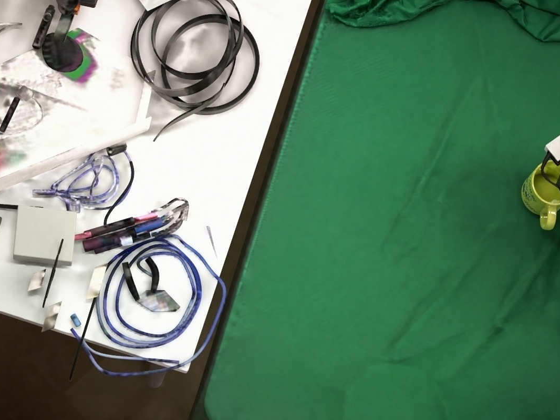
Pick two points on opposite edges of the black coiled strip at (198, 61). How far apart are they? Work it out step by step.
Physical size ≈ 23.2 cm
Edge pixels: (140, 76), (257, 46)
Apparent size = √((257 − 140)² + (76 − 46)²) = 121 px
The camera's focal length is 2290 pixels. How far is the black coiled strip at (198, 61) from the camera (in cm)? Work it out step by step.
Depth = focal length × physical size ÷ apparent size = 2290 × 23.2 ÷ 121 = 439.1 cm
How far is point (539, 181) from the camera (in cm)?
430.3
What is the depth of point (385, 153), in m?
4.32
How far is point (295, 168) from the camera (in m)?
4.30
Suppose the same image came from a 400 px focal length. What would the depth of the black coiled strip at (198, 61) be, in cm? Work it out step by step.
Depth = focal length × physical size ÷ apparent size = 400 × 23.2 ÷ 121 = 76.7 cm
